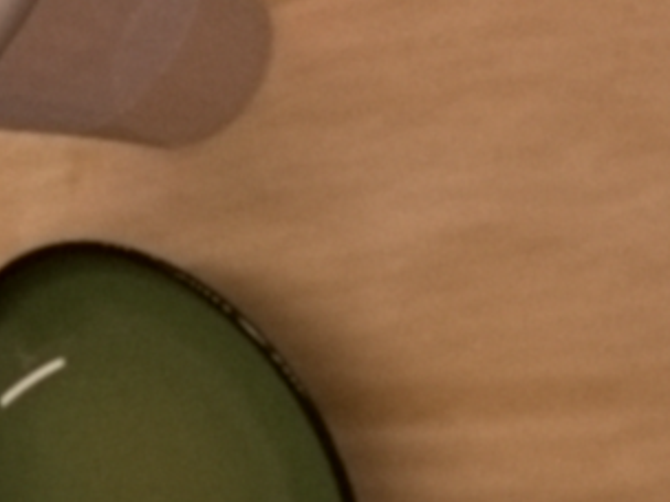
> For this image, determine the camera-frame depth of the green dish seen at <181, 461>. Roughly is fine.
8 in
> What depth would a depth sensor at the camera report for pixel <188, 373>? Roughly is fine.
8 in
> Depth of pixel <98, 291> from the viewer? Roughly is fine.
7 in
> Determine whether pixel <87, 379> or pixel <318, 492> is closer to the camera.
pixel <318, 492>
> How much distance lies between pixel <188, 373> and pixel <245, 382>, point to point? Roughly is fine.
1 in
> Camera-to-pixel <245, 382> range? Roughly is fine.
7 in
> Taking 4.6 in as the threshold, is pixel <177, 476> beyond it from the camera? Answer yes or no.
yes
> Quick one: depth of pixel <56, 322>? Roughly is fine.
8 in
